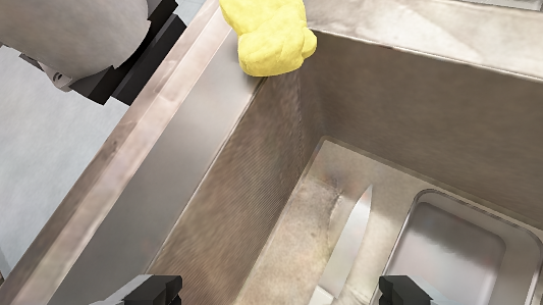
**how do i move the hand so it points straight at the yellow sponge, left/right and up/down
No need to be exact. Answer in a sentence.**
Shift 0.02 m to the left and 0.16 m up.

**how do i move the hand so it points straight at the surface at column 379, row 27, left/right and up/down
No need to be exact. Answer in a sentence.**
Shift 0.09 m to the right and 0.18 m up.

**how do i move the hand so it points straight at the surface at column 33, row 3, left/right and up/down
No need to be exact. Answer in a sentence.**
Shift 0.24 m to the left and 0.20 m up.

